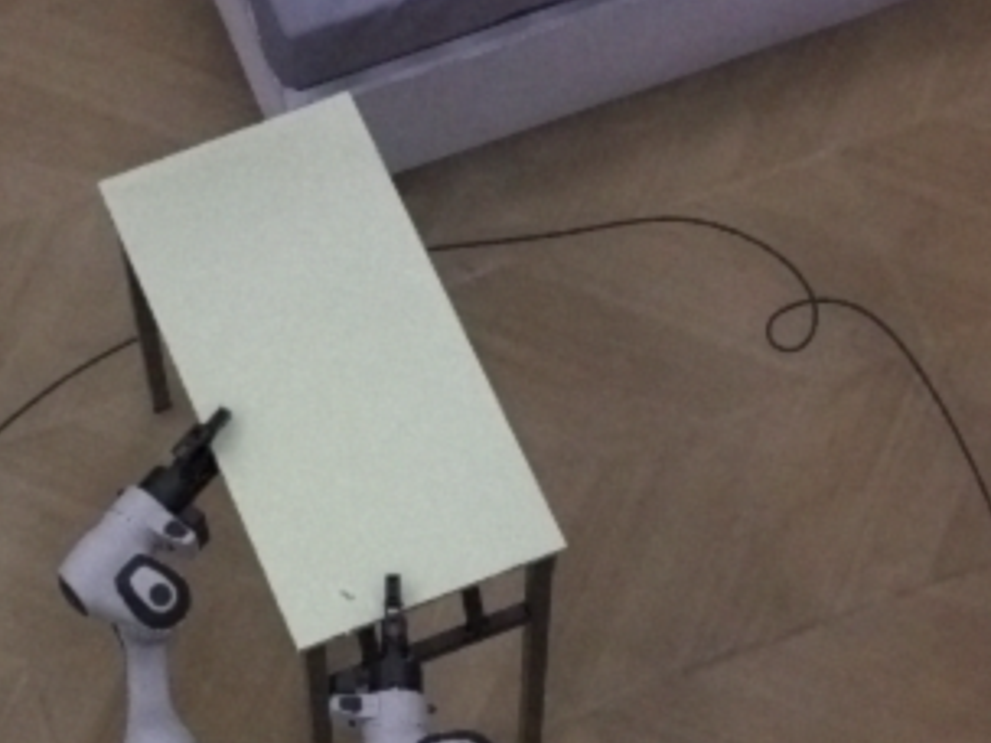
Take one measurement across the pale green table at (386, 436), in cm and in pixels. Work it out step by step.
Actual size ~ 39.6 cm
Endpoints: (231, 499), (492, 394)
Size in the image = sqrt((492 - 231)**2 + (499 - 394)**2) = 281 px
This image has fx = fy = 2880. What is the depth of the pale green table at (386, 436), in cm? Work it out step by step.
Distance = focal length * actual size / size in the image = 2880 * 39.6 / 281 = 405.9 cm
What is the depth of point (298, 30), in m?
4.64
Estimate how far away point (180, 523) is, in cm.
395.8
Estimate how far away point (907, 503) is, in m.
4.75
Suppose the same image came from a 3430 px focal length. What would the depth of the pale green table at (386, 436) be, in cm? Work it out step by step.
Distance = focal length * actual size / size in the image = 3430 * 39.6 / 281 = 483.4 cm
